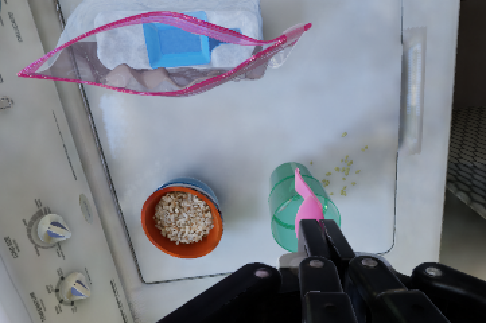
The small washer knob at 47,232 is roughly 35 millimeters across.
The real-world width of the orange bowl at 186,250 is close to 113 millimeters.
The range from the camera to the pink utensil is 186 millimeters.
